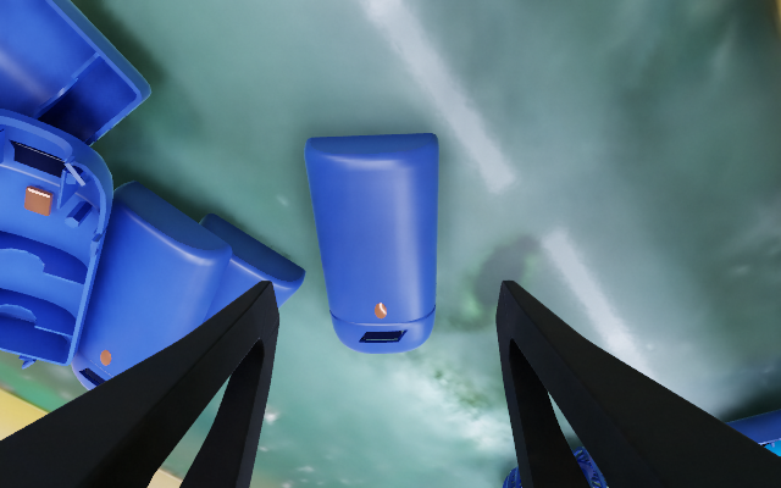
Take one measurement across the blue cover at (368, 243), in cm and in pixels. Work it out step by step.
Actual size ≈ 4.0 cm
Endpoints: (318, 243), (436, 243)
Apparent size = 436 - 318 = 118 px
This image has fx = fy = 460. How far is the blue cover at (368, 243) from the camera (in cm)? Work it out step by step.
Distance = focal length * actual size / apparent size = 460 * 4.0 / 118 = 15.6 cm
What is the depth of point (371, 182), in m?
0.14
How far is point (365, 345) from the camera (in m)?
0.18
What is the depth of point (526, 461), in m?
0.10
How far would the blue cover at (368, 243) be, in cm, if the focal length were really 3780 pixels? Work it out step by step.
Distance = focal length * actual size / apparent size = 3780 * 4.0 / 118 = 128.1 cm
